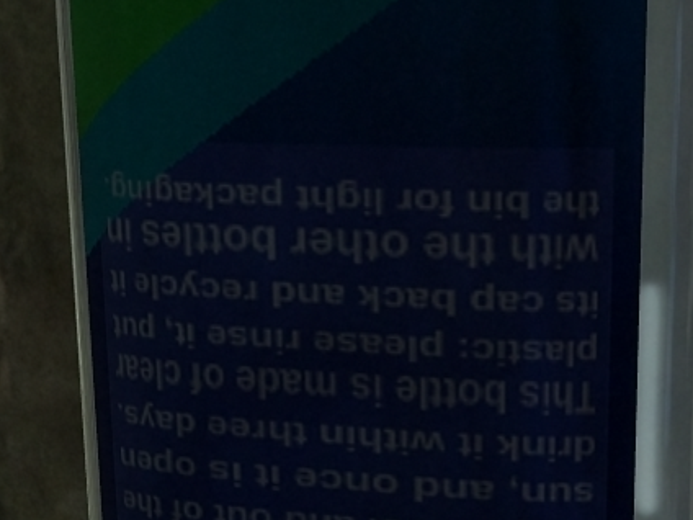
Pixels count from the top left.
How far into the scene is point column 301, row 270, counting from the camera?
0.131m
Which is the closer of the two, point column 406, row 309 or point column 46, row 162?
point column 406, row 309
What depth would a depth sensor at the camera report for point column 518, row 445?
0.128m
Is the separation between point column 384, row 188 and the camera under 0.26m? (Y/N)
Y
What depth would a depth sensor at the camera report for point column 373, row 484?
0.132m
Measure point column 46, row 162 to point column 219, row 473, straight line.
0.079m
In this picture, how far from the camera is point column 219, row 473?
0.137m
